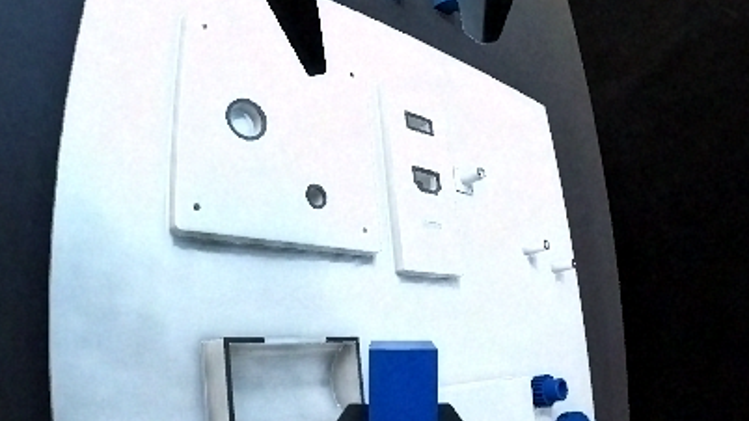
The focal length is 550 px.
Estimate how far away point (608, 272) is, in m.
0.503
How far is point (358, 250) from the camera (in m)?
0.270
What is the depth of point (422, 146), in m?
0.322
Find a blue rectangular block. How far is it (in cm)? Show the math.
Pixel: (397, 384)
Edge pixels: (369, 403), (437, 403)
Size in the image = 437 - 369 = 68 px
Real size: about 1.2 cm
Distance from the camera = focal length * real size / size in the image = 550 * 1.2 / 68 = 9.7 cm
